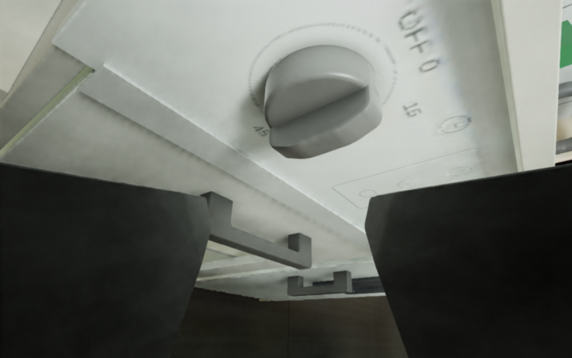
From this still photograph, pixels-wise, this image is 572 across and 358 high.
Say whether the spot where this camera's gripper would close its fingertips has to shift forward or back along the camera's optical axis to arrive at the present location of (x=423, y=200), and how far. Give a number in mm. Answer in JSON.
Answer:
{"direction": "back", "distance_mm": 35}

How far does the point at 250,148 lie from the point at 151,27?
69 mm

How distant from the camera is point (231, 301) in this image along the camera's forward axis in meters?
0.684

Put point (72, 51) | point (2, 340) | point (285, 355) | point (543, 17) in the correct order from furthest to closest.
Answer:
point (285, 355) → point (72, 51) → point (543, 17) → point (2, 340)

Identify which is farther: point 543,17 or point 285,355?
point 285,355

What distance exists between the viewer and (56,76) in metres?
0.114

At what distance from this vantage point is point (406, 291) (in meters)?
0.062

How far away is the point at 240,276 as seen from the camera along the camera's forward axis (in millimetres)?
448

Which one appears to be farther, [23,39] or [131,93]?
[23,39]

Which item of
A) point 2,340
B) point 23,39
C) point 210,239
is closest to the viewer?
point 2,340

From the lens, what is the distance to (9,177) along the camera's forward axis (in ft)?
0.088

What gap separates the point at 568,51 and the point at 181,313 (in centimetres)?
41.5

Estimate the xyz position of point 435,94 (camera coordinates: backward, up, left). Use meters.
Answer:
(-0.115, 0.031, -0.055)

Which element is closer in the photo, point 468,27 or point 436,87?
point 468,27

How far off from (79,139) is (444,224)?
0.161 m

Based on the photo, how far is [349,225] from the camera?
0.239 meters

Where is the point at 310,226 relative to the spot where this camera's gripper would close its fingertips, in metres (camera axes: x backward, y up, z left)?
(-0.163, -0.030, -0.019)

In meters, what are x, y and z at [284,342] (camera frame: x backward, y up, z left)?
(-0.790, -0.416, 0.004)

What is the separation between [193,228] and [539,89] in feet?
0.365

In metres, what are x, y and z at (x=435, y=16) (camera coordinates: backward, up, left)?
(-0.088, 0.046, -0.042)

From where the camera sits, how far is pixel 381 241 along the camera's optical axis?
75mm

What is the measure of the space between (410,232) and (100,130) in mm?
140

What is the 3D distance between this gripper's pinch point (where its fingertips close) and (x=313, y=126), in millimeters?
30

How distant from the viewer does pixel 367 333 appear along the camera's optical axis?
1178 millimetres

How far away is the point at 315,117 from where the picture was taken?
10.2cm

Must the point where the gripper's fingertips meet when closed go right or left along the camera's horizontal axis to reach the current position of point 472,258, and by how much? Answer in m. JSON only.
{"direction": "right", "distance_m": 0.024}

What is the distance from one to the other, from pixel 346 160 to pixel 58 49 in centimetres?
12.4
